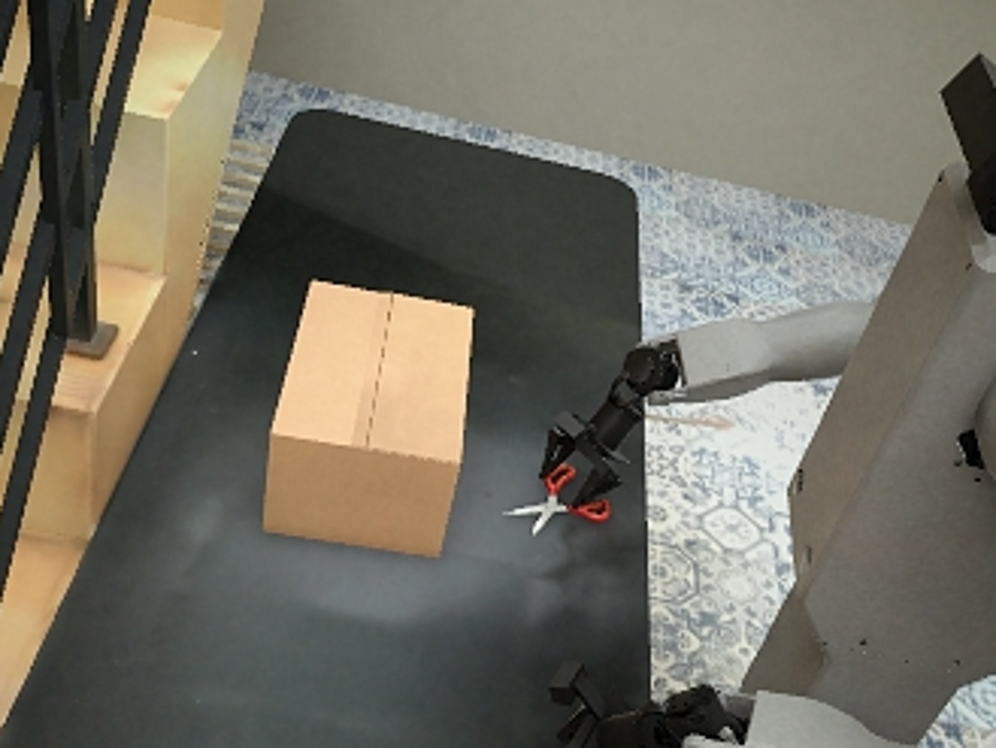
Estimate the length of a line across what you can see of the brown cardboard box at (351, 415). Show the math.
True size ≈ 23.6 cm
Edges: (278, 404), (462, 433)
Size in pixels = sqrt((462 - 278)^2 + (433 - 404)^2) = 186 px
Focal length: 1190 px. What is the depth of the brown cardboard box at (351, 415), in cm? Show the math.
Depth = focal length * true size / size in pixels = 1190 * 23.6 / 186 = 151.0 cm
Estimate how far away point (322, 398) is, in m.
1.53
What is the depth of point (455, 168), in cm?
241.7
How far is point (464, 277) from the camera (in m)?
2.13
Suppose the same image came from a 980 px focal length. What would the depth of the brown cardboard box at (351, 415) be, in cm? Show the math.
Depth = focal length * true size / size in pixels = 980 * 23.6 / 186 = 124.3 cm
